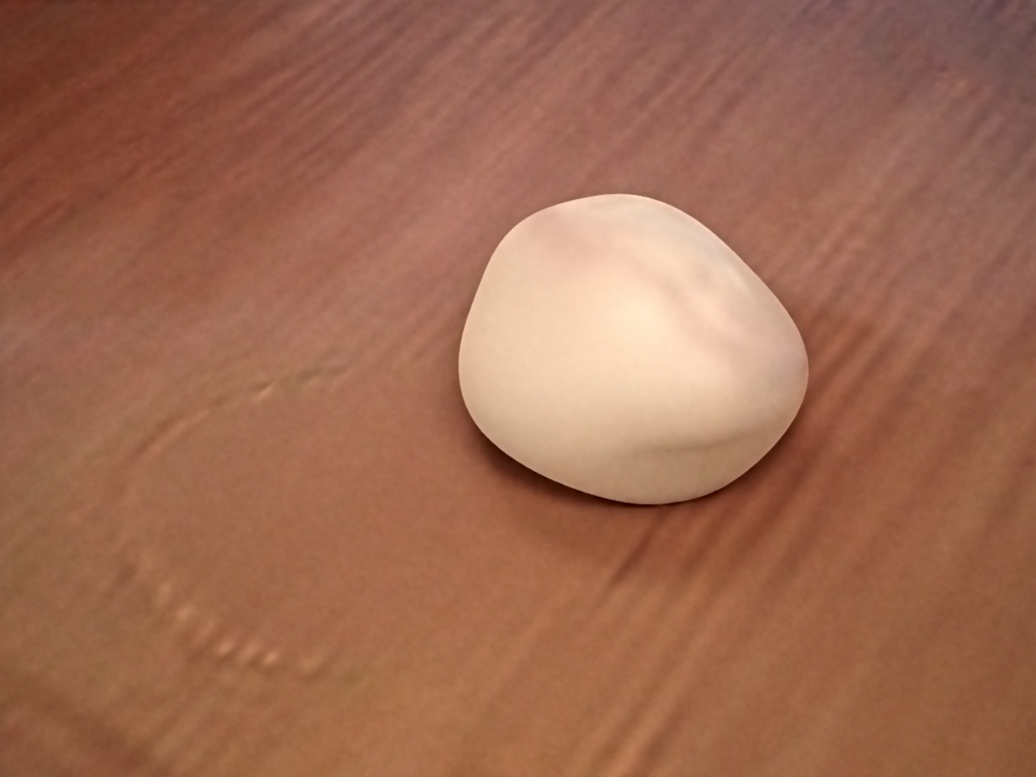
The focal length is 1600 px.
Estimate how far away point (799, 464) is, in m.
0.240
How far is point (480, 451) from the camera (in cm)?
24.9
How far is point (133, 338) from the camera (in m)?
0.277
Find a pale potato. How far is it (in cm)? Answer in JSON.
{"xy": [689, 392], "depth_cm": 21.6}
